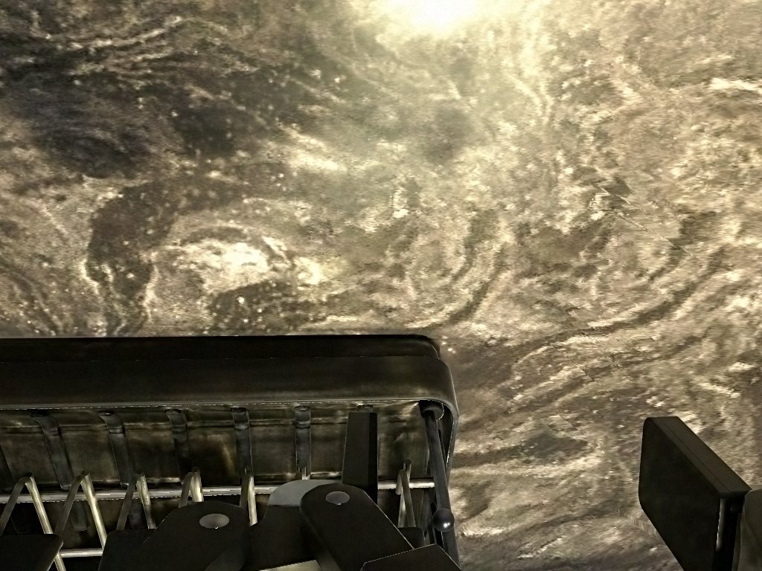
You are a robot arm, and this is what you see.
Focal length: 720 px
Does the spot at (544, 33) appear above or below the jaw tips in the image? above
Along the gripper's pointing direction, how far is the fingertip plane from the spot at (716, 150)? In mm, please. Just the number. 163
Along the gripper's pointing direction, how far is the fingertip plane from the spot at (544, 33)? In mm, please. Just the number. 137
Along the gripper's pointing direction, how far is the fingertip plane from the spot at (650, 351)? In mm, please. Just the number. 208
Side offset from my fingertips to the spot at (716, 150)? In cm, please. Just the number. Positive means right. 11.9
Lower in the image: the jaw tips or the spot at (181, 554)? the spot at (181, 554)
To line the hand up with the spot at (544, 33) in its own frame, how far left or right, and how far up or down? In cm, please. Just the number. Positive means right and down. [3.5, -10.6]
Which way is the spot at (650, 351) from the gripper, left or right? right
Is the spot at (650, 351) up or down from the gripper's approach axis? down
